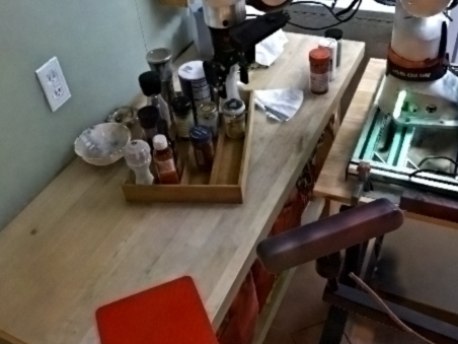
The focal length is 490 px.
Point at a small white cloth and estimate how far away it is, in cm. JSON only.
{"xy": [281, 102], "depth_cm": 130.5}
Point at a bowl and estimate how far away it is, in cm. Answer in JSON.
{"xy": [100, 138], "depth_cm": 124.6}
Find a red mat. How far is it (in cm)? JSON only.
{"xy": [177, 331], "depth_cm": 84.0}
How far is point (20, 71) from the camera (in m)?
1.034
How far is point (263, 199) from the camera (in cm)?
105.6
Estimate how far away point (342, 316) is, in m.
1.711
